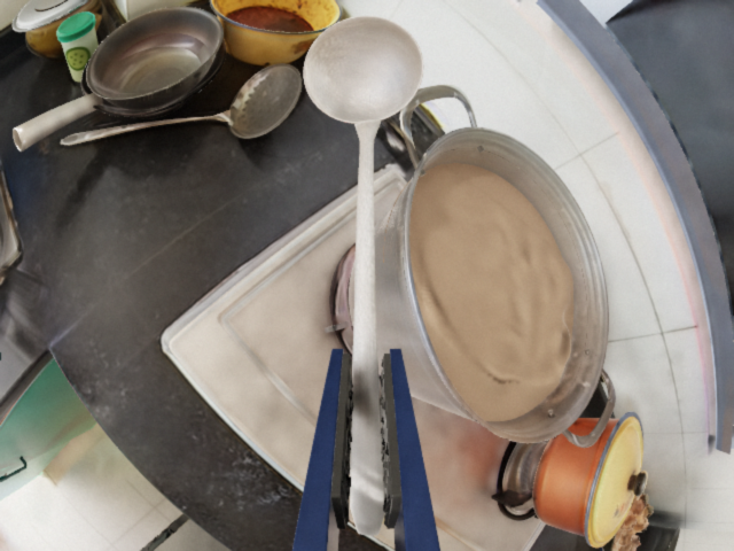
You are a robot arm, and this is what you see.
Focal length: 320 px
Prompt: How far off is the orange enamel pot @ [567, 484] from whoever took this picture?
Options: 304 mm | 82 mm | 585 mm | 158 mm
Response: 304 mm

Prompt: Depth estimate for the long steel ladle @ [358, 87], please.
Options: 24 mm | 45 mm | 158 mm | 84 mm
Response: 158 mm

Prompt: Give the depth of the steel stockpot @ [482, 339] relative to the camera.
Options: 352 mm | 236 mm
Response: 236 mm

